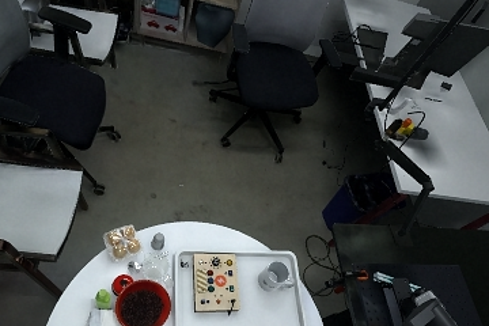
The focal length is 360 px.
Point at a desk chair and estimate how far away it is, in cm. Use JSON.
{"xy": [277, 63], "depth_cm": 232.6}
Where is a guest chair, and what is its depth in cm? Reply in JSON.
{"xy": [78, 53], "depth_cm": 189.4}
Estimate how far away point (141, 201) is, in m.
2.137
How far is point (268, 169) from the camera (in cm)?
251.9
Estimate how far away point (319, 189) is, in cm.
255.5
